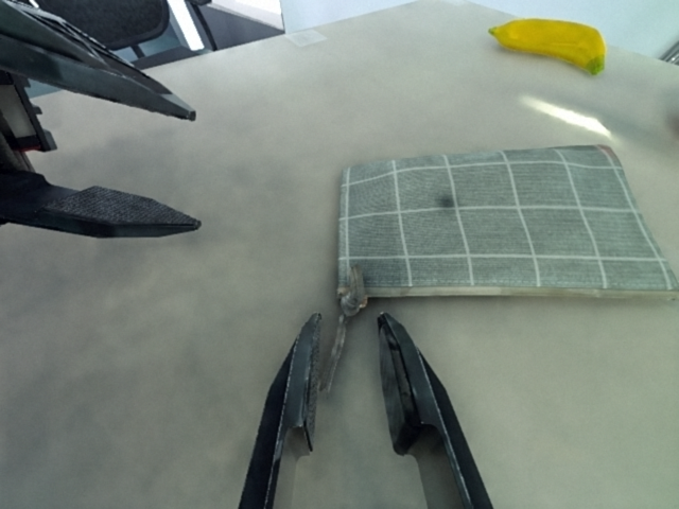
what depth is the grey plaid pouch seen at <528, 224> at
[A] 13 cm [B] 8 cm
[A] 13 cm
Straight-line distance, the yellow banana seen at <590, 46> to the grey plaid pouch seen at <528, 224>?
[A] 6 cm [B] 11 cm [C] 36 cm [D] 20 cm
[C] 36 cm
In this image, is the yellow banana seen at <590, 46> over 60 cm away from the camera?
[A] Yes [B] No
[B] No
